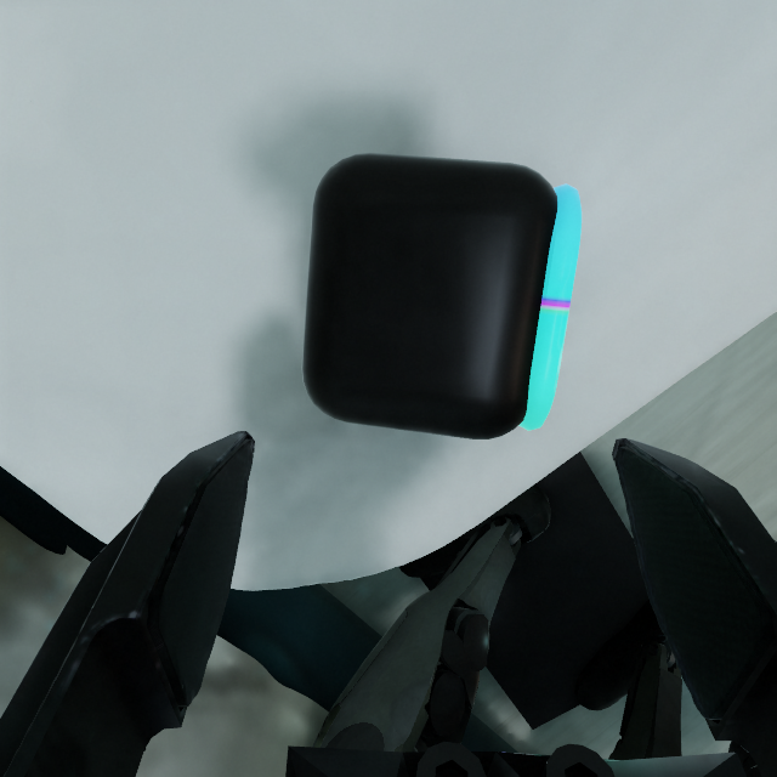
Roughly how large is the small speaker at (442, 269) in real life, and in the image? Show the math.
True size ≈ 7.3 cm
Opposite edges: (430, 433), (451, 158)
Size in pixels = √((451 − 430)² + (433 − 158)²) = 276 px
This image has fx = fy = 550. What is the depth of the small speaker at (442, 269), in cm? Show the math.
Distance = focal length × true size ÷ size in pixels = 550 × 7.3 ÷ 276 = 14.5 cm
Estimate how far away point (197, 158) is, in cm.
22.7
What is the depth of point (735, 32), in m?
0.188
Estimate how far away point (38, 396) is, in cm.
23.7
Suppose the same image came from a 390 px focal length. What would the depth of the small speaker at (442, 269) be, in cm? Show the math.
Distance = focal length × true size ÷ size in pixels = 390 × 7.3 ÷ 276 = 10.3 cm
